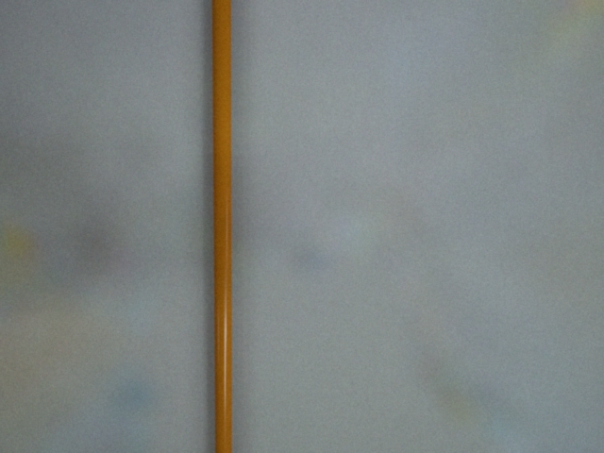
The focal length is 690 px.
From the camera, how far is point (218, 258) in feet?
0.508

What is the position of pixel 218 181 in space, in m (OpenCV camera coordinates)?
(-0.018, -0.010, 0.151)

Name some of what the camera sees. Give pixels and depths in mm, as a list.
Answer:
- orange stick (223, 18): 144 mm

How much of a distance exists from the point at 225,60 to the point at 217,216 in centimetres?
3.4

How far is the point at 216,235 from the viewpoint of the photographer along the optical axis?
6.06 inches

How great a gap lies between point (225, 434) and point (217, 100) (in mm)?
77

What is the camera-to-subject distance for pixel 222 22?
0.145 metres

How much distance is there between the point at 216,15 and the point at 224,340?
0.071 m

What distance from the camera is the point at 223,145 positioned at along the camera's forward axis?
150 millimetres

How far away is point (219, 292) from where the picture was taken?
0.513 ft

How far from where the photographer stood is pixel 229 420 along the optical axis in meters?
0.163

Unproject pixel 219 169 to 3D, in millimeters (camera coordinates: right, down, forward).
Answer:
(-18, -12, 151)

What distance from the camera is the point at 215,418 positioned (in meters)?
0.163

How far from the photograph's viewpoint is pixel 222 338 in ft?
0.520
